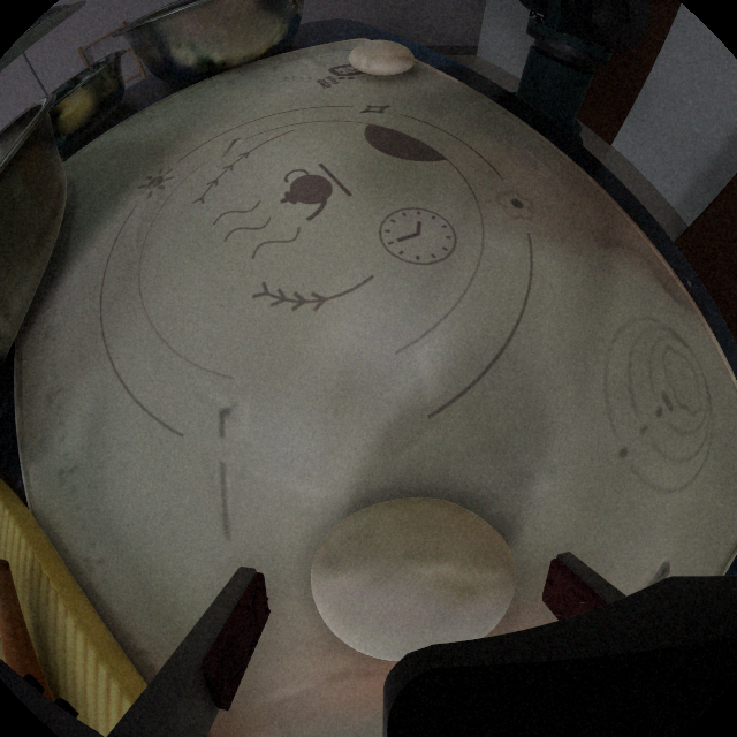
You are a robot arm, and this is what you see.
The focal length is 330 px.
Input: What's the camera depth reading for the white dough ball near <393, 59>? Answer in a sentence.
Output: I'd estimate 20.6 cm.
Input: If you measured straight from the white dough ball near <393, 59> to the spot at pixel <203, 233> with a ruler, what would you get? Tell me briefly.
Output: Approximately 23.7 cm.
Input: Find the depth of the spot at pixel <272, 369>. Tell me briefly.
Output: Around 13.5 cm.
